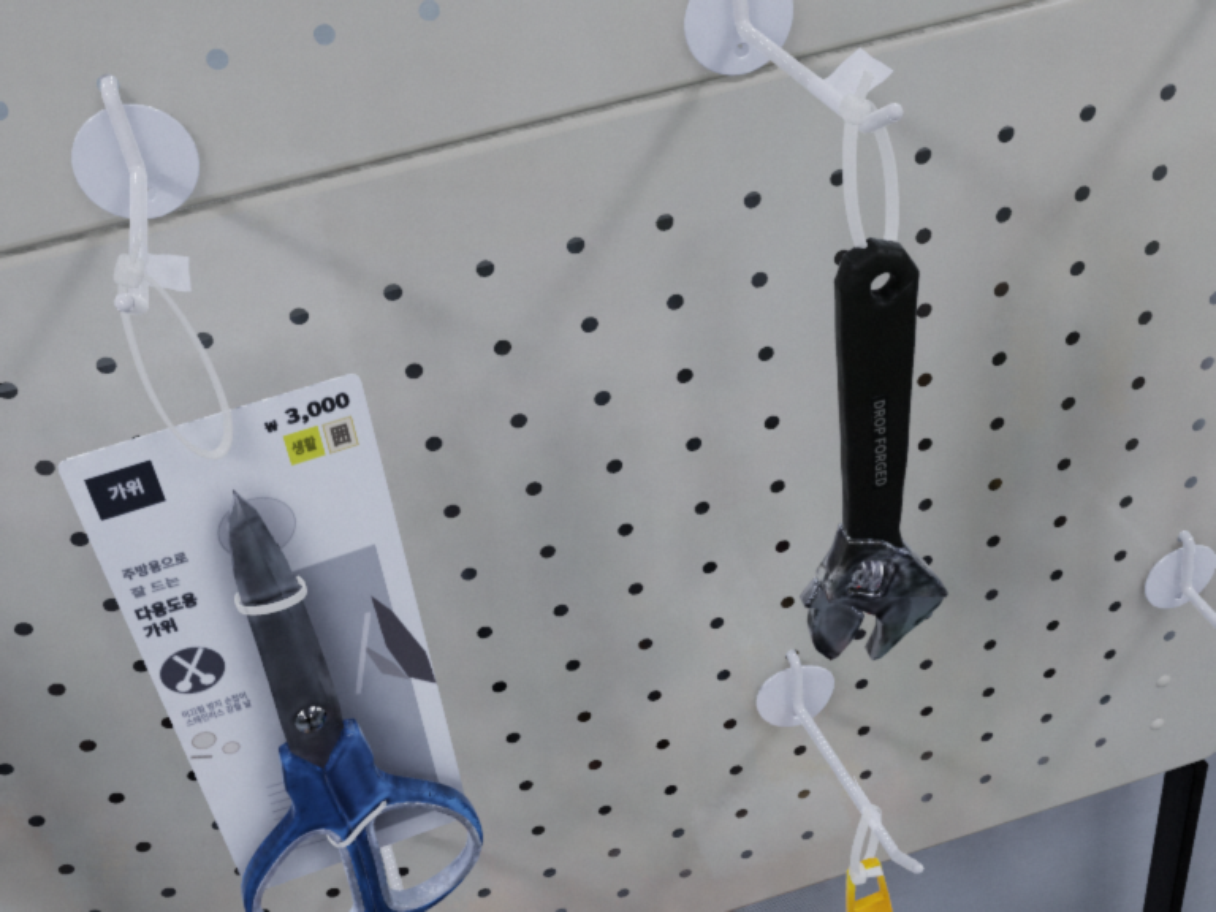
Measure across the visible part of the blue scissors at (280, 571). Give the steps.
True size ≈ 7.5 cm
Edges: (123, 614), (400, 539)
Size in pixels = sqrt((400 - 123)^2 + (614 - 539)^2) = 287 px
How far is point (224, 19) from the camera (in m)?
0.36
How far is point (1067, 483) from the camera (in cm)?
54.5
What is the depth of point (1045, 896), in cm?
78.4
